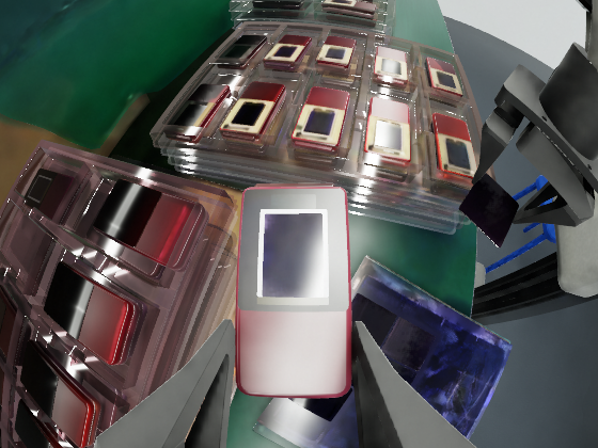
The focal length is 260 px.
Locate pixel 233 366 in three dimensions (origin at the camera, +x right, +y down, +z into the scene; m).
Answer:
(-0.029, 0.063, 0.104)

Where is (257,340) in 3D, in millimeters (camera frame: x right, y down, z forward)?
(-18, 52, 109)

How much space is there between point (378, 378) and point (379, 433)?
0.122 ft

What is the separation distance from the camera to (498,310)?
51.8 centimetres

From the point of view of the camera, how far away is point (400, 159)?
263mm

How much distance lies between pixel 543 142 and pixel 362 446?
176 mm

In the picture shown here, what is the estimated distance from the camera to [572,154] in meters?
0.085

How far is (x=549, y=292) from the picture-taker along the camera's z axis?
34.1 centimetres

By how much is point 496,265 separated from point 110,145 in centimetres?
142.1

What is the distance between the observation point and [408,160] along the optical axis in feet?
0.861

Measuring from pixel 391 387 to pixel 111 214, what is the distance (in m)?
0.227

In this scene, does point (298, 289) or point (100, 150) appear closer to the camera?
point (298, 289)

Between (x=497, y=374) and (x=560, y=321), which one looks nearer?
(x=497, y=374)

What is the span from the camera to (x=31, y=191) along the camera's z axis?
0.666 ft

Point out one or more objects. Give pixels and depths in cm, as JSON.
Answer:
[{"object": "rounded rectangular slab", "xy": [287, 283], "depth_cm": 11.6}, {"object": "dark blue panel", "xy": [466, 345], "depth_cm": 27.2}]

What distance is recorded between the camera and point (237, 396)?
0.273m

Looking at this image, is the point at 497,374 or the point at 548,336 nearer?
the point at 497,374

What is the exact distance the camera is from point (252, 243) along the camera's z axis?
122 millimetres
